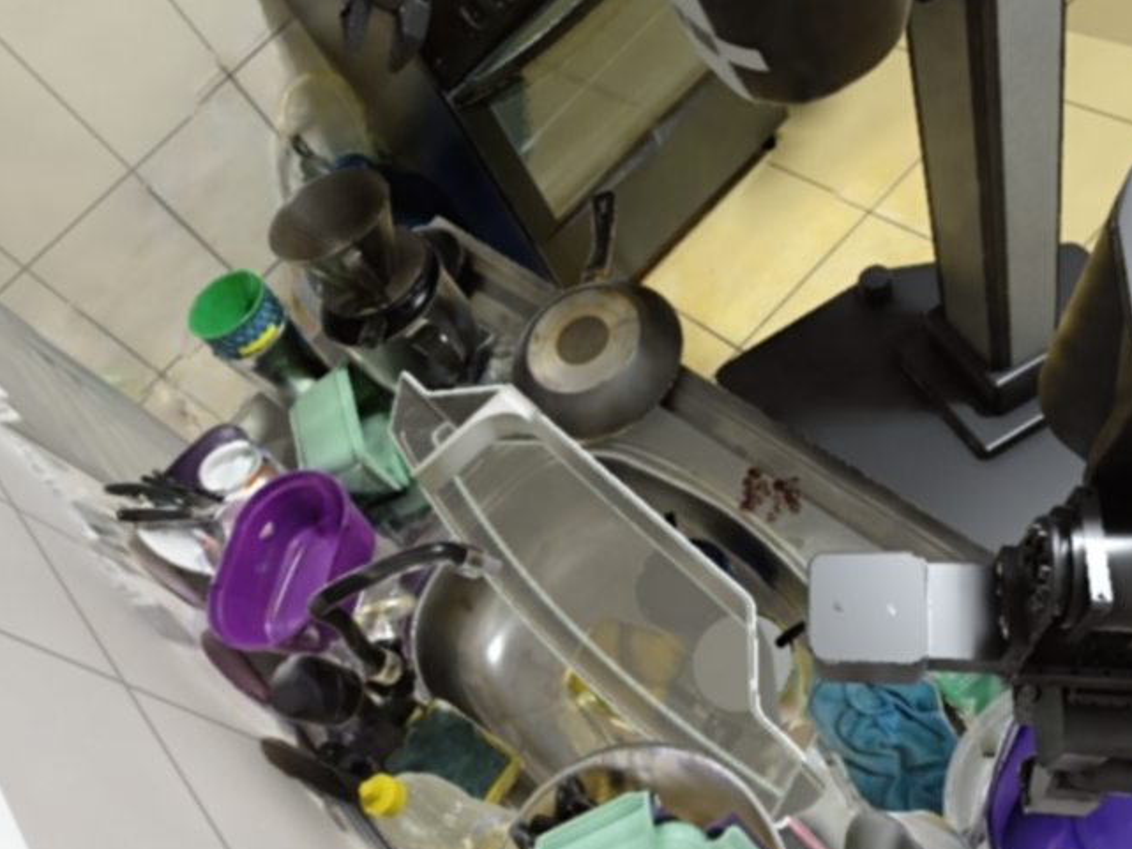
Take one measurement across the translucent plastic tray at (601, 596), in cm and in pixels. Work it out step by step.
Real size ≈ 16.3 cm
Edges: (552, 652), (667, 522)
Size in the image = sqrt((667 - 552)^2 + (652 - 522)^2) = 174 px
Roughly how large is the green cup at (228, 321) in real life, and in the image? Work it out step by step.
Real size ≈ 9.1 cm
Edges: (206, 344), (266, 285)
Size in the image = sqrt((266 - 206)^2 + (344 - 285)^2) = 84 px
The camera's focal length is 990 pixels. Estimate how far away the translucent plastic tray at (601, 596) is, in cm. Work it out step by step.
Depth = focal length * real size / size in the image = 990 * 16.3 / 174 = 92.7 cm
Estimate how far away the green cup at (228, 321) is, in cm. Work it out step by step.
Depth = focal length * real size / size in the image = 990 * 9.1 / 84 = 107.2 cm
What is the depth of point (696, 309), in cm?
217.3
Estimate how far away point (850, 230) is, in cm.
213.3
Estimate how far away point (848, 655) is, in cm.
37.9
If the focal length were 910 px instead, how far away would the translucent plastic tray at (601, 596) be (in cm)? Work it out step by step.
Depth = focal length * real size / size in the image = 910 * 16.3 / 174 = 85.2 cm
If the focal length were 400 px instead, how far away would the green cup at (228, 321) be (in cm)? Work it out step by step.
Depth = focal length * real size / size in the image = 400 * 9.1 / 84 = 43.3 cm
